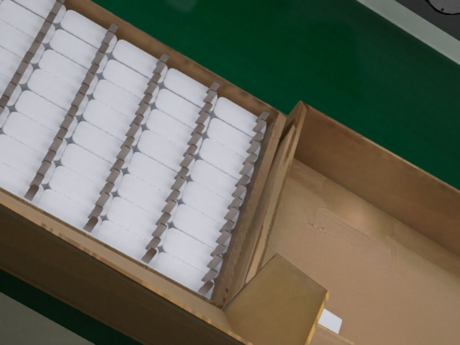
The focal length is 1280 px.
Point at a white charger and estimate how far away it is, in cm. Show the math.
Position in the image: (81, 26)
Opposite edges: (63, 16), (116, 42)
Size in the image = sqrt((116 - 63)^2 + (42 - 16)^2) = 59 px
True size: about 5.0 cm
Depth = focal length * true size / size in the image = 1280 * 5.0 / 59 = 108.5 cm
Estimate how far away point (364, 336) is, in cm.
110.5
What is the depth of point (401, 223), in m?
1.227
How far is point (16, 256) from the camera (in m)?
0.661
